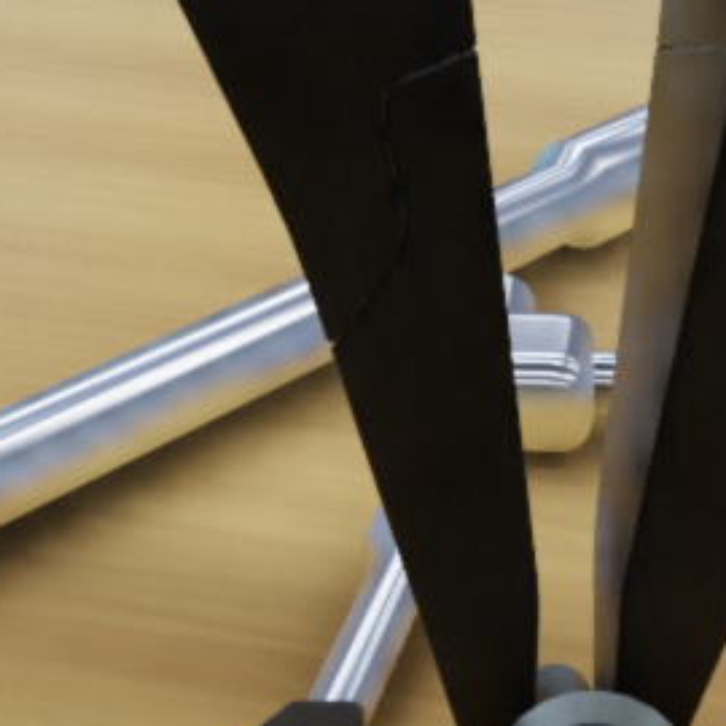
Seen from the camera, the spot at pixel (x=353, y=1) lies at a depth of 10.6 cm.
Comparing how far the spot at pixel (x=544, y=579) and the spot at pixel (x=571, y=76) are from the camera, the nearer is the spot at pixel (x=544, y=579).
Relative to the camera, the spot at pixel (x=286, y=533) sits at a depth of 28.5 cm.
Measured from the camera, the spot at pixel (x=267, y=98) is 10.9 cm away.
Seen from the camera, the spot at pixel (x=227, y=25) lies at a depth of 10.7 cm.
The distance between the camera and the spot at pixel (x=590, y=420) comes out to 29.9 cm.
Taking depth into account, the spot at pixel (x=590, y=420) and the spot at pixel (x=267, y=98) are 19.5 cm apart.
